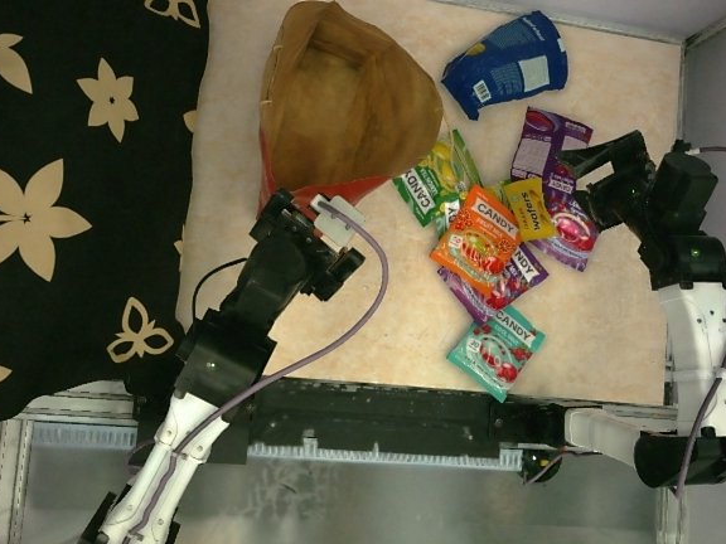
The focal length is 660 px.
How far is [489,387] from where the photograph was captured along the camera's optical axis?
117.0cm

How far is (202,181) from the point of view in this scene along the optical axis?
1.117 meters

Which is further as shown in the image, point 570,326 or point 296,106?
point 570,326

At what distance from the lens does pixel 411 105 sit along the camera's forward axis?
101.1cm

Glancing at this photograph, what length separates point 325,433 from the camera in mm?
1127

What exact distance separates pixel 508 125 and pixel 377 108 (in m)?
0.286

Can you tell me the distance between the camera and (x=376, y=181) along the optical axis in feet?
3.055

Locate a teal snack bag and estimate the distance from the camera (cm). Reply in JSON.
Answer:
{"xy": [484, 359], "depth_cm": 116.7}

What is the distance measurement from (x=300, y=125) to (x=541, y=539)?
856 mm

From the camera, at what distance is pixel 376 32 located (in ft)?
3.157

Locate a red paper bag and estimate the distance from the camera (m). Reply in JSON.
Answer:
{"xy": [391, 112], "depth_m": 1.063}

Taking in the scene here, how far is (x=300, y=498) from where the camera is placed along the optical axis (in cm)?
111.2

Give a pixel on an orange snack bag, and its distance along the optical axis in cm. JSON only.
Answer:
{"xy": [483, 241], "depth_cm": 115.3}

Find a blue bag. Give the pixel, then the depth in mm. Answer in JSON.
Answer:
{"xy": [540, 57], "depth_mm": 1219}

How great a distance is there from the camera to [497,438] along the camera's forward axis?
3.847ft

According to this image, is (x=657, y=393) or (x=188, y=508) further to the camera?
(x=657, y=393)

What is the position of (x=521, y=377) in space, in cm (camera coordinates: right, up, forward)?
(28.8, -19.2, 120.8)

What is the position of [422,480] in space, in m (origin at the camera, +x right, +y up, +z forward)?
(0.105, -0.366, 1.157)

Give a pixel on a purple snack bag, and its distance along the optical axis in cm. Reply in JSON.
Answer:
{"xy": [512, 285], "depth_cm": 117.6}

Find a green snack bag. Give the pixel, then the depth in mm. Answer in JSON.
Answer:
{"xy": [454, 200], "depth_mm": 1169}

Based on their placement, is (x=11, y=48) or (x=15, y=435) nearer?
(x=11, y=48)

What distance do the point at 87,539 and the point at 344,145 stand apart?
0.748 m

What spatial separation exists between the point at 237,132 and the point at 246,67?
0.118 m
